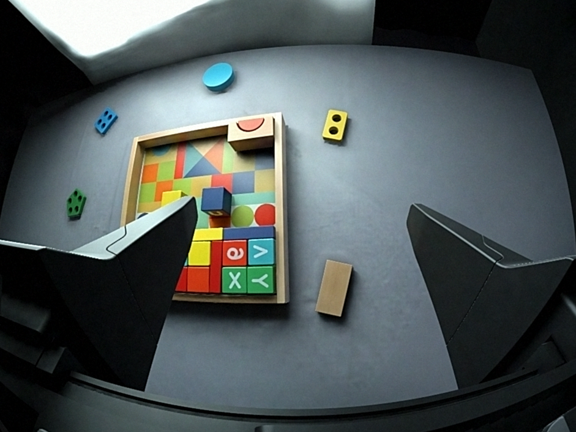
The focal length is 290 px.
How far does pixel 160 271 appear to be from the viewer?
0.266 feet

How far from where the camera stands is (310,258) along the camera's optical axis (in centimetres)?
33.2

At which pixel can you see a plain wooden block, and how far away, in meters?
[333,292], 0.304 meters

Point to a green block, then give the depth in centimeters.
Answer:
(235, 285), 30.2 centimeters

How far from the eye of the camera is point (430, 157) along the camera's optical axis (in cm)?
33.6

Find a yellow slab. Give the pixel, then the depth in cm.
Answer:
[336, 137], 35.3 cm

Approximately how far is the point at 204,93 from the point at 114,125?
19.0 centimetres

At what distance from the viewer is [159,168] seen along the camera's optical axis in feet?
1.281

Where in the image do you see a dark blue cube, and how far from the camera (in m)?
(220, 201), 0.328 m

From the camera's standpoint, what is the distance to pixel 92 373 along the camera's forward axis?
0.166ft

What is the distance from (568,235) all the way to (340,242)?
1.163 feet

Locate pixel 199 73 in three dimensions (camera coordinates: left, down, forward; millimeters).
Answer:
(153, -246, 433)

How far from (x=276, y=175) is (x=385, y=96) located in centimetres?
20.0

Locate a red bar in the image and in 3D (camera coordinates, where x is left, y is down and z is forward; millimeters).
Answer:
(216, 265), at (80, 56, 311)

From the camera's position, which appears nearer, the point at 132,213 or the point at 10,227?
the point at 132,213

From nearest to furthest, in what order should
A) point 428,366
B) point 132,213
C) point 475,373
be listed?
point 475,373 → point 428,366 → point 132,213

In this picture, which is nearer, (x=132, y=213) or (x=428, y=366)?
(x=428, y=366)

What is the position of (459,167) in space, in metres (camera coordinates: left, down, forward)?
(-0.226, -0.064, 0.326)

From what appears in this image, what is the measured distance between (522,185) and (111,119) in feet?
2.243

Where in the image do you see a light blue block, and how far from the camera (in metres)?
(266,247), 0.306 metres

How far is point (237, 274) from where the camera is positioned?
305 millimetres

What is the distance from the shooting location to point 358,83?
0.378 meters

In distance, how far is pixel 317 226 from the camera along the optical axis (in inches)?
13.36
